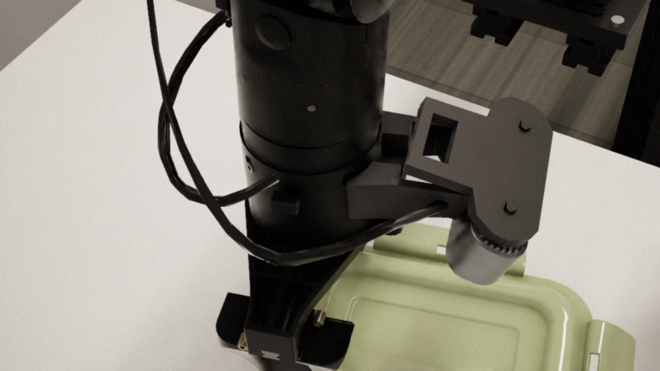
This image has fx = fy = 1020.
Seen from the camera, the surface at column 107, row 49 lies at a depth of 72.7 cm.
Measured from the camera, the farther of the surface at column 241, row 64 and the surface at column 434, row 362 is the surface at column 434, row 362.
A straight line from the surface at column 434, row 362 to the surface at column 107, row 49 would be 36.5 cm long.
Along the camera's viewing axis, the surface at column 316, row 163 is 38.4 cm out.
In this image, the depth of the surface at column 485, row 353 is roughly 49.4 cm.
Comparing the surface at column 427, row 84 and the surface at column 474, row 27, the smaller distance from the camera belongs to the surface at column 474, row 27.
